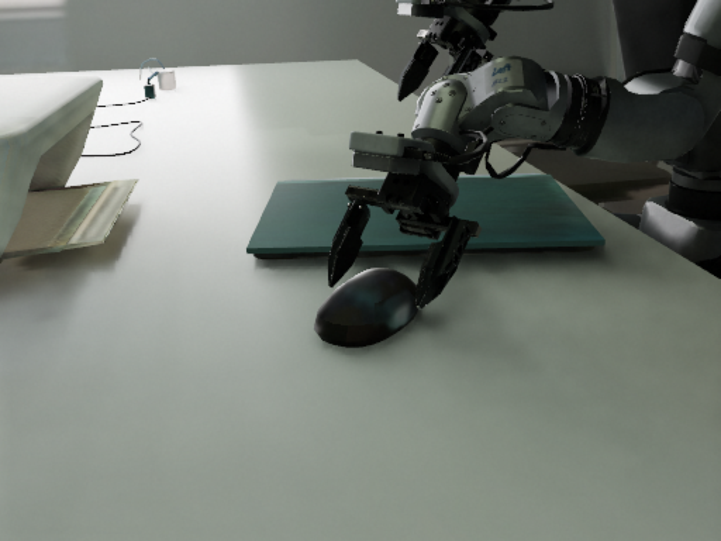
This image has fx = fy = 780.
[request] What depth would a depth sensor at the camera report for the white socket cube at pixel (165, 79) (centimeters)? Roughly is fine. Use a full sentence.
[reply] The camera sees the white socket cube at pixel (165, 79) at a depth of 192 cm.
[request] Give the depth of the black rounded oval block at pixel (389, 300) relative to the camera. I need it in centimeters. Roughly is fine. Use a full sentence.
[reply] The black rounded oval block at pixel (389, 300) sits 60 cm from the camera.
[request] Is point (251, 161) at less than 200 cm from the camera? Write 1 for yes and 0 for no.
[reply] 1
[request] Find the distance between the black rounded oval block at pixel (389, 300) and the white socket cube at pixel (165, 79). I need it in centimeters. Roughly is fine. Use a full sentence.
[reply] The estimated distance from the white socket cube at pixel (165, 79) to the black rounded oval block at pixel (389, 300) is 149 cm.
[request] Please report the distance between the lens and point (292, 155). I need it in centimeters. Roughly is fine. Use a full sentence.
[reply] Relative to the camera, point (292, 155) sits at a depth of 120 cm.
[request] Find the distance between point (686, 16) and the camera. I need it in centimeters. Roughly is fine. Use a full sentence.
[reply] By my estimate, point (686, 16) is 72 cm from the camera.
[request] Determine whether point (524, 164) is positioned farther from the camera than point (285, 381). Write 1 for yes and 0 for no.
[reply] 1
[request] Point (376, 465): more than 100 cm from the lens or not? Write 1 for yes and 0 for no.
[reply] 0
